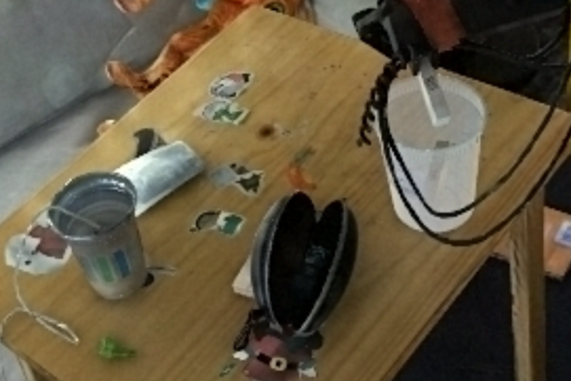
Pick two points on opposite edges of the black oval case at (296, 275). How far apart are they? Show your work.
True span ~ 9.6 cm
Edge pixels: (250, 267), (347, 285)
Span in the image = sqrt((347 - 250)**2 + (285 - 267)**2) = 99 px
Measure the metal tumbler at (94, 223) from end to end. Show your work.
True span ~ 13.8 cm
Edge pixels: (87, 172), (104, 296)
Span in the image = sqrt((104 - 87)**2 + (296 - 172)**2) = 125 px
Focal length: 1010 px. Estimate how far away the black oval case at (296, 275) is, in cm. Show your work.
Distance = focal length * true span / span in the image = 1010 * 9.6 / 99 = 97.9 cm
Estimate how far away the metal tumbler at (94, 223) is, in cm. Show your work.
Distance = focal length * true span / span in the image = 1010 * 13.8 / 125 = 111.5 cm
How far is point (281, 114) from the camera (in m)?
1.278
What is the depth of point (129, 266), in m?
1.082
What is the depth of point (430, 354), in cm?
158.7
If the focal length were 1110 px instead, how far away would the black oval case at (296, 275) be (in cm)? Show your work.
Distance = focal length * true span / span in the image = 1110 * 9.6 / 99 = 107.6 cm
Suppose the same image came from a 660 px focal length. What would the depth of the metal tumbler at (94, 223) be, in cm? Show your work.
Distance = focal length * true span / span in the image = 660 * 13.8 / 125 = 72.9 cm
